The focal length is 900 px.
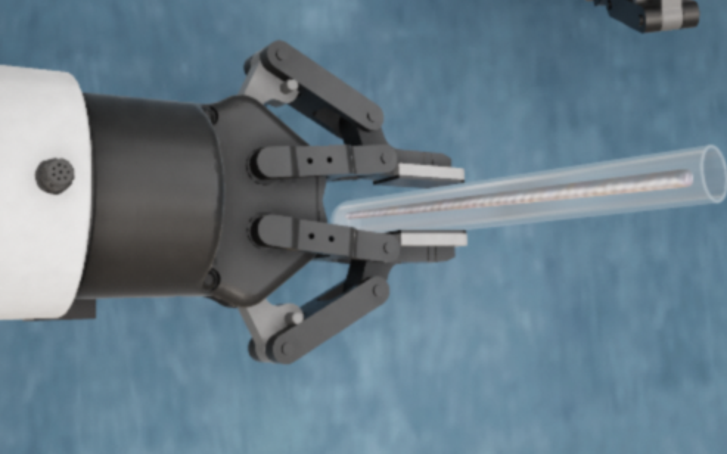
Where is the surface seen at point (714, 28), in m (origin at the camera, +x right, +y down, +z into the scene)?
(0.210, -0.118, 0.533)

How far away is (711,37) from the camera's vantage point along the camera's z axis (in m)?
0.533

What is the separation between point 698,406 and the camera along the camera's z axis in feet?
1.687

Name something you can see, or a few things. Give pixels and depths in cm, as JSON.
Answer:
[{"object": "clear tube", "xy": [699, 173], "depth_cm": 31.5}]

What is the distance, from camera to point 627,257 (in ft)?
1.712

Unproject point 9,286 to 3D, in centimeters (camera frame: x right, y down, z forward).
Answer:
(-11.2, 1.9, 28.7)

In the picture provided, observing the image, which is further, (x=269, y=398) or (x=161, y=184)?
(x=269, y=398)

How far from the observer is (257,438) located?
514 mm

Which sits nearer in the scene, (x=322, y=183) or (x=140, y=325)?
(x=322, y=183)

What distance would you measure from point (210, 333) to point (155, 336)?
0.031m

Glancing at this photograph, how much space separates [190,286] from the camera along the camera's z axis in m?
0.331

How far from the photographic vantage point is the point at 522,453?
1.681ft

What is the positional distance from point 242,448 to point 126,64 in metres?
0.235

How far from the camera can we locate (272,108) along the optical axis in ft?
1.740

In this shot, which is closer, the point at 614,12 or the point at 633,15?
the point at 633,15

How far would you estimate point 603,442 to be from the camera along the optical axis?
1.682 feet

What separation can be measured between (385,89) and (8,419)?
288 mm

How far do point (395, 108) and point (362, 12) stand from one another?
62mm
